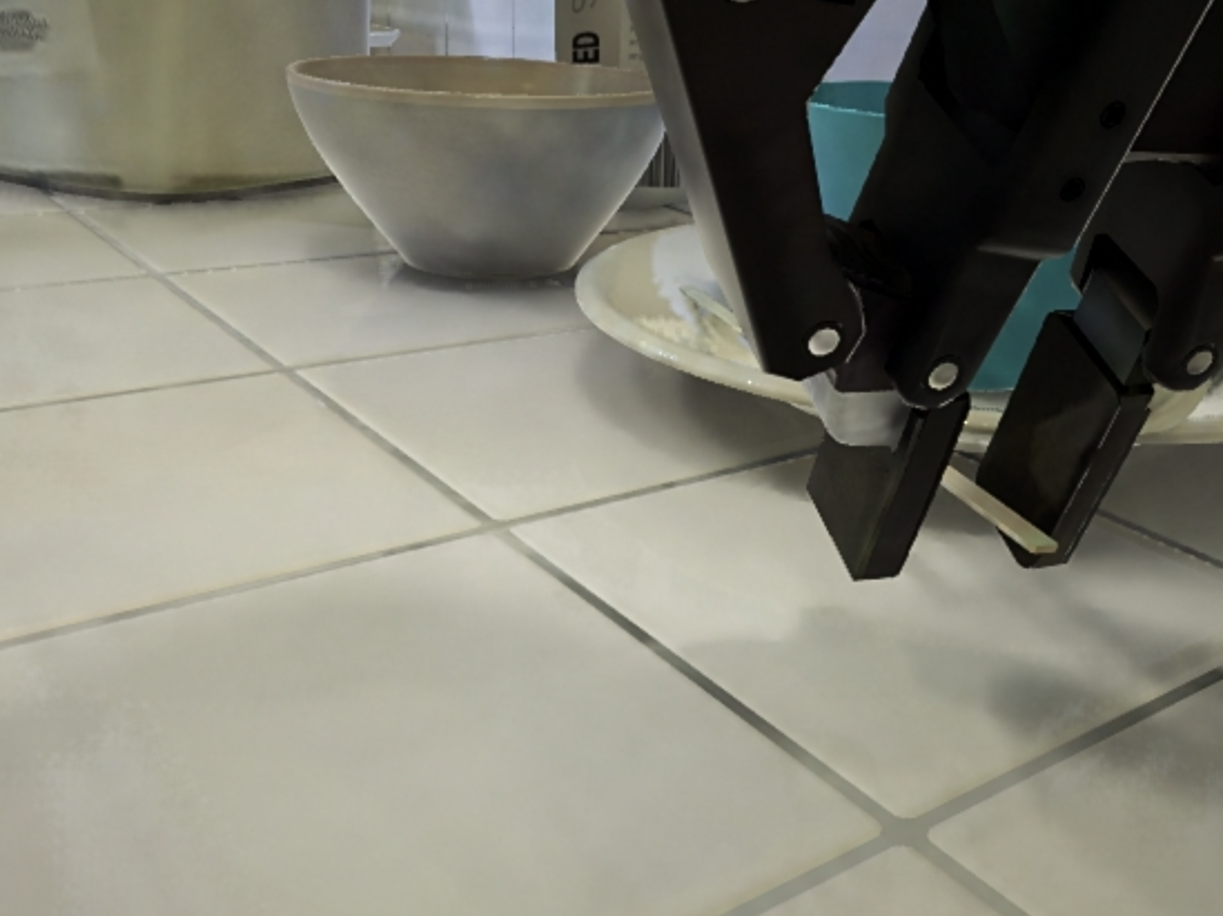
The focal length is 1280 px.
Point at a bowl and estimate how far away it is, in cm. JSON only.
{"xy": [580, 134], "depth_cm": 38.5}
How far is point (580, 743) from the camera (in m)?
0.180
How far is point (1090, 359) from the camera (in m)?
0.188
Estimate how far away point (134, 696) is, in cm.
18.4
